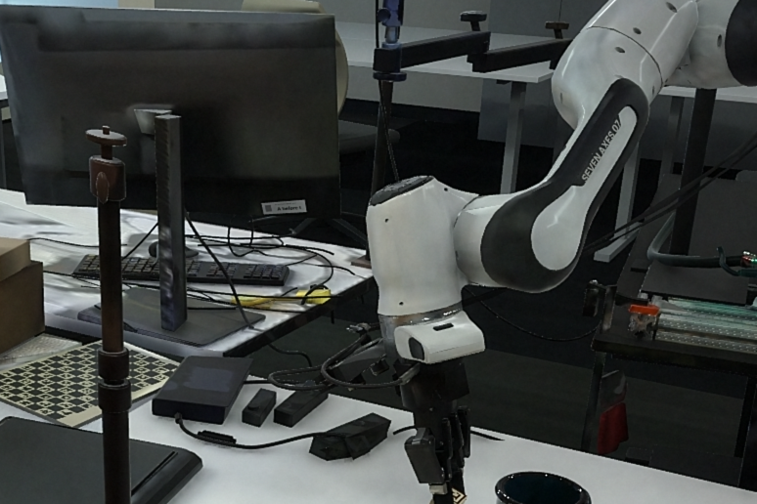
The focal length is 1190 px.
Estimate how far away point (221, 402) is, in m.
1.719
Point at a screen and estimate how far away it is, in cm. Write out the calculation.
Location: (156, 71)
Endpoints: (163, 8), (173, 341)
Apparent size = sqrt((173 - 163)^2 + (341 - 8)^2) = 333 px
Physical size: about 55.0 cm
Depth = focal length * physical size / apparent size = 1190 * 55.0 / 333 = 196.5 cm
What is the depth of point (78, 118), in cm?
202.5
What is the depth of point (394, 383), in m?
1.206
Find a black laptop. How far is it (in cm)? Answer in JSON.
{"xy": [26, 499], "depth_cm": 144.3}
